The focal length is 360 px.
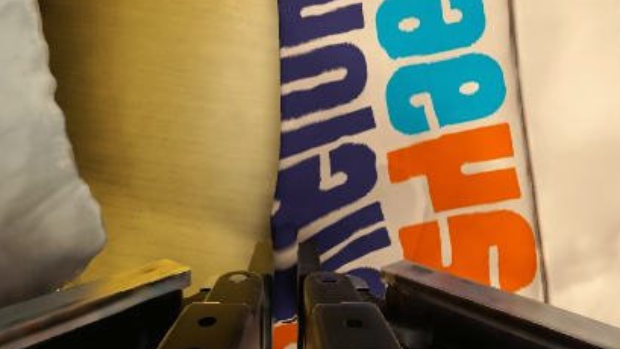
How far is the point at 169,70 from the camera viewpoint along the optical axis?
0.138 meters

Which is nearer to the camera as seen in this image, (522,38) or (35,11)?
(35,11)

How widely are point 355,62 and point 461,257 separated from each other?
80mm

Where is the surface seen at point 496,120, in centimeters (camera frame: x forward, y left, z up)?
(13.4, -6.7, 2.0)

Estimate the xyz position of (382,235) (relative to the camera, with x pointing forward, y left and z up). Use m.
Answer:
(0.135, -0.026, -0.022)

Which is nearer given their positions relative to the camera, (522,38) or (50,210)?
(50,210)

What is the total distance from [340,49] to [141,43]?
0.077 meters

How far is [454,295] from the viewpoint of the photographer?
74 mm

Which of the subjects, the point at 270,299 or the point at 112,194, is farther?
the point at 112,194

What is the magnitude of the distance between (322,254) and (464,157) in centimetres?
6.2

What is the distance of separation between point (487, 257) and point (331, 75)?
87mm

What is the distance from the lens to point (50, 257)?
87 mm

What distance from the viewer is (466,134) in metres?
0.134

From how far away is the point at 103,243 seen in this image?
0.318 ft

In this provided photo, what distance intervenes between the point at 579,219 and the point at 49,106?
0.173m

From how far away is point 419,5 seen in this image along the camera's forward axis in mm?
131

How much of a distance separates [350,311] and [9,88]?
98mm

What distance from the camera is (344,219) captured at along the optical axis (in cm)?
13.3

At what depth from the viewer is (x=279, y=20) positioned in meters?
0.132

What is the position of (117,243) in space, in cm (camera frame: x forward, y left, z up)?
(14.5, 7.8, -2.8)

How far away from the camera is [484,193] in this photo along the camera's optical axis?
136mm
